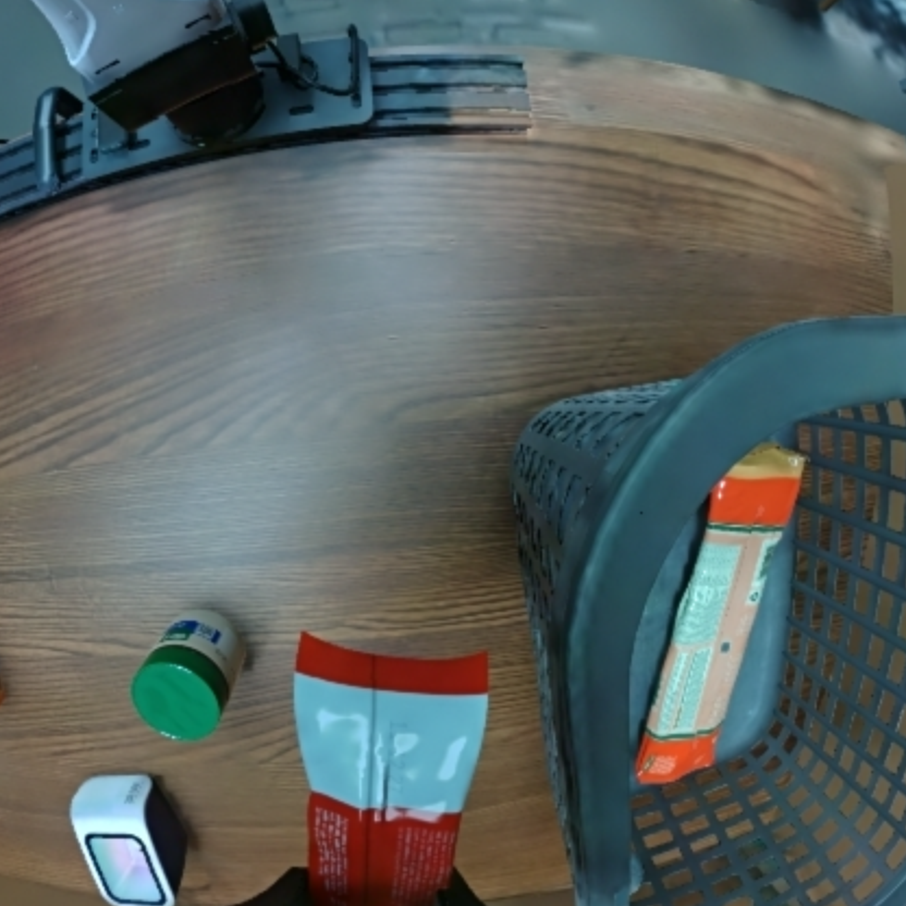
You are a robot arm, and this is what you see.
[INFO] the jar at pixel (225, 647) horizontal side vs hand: Left.
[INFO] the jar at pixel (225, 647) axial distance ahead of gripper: 26 centimetres.
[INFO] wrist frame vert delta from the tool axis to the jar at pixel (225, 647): Up: 1 centimetre.
